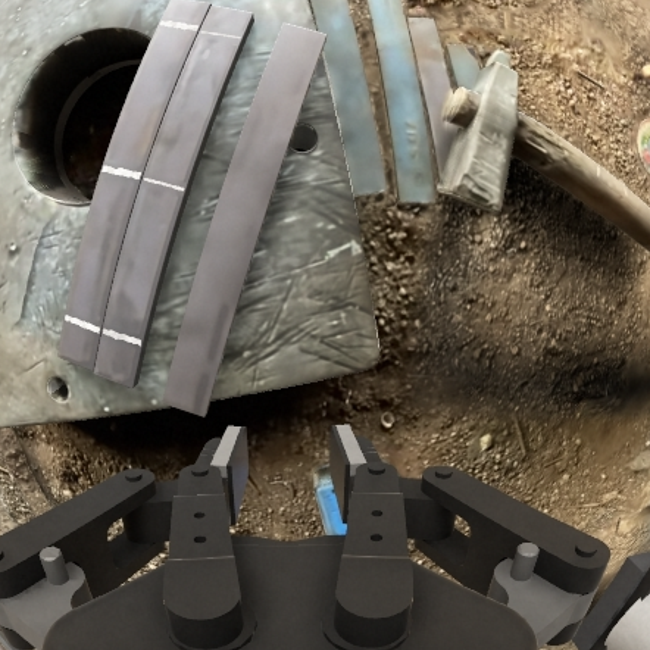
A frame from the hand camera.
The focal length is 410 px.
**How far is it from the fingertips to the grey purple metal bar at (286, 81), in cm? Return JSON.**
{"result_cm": 17}

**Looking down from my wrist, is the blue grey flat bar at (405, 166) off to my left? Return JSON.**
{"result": false}

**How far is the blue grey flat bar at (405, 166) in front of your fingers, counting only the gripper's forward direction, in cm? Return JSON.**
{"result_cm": 12}

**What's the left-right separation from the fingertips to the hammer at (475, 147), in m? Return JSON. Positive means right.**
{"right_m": 0.12}

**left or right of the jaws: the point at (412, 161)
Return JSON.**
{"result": "right"}

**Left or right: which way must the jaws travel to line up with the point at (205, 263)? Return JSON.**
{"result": "left"}

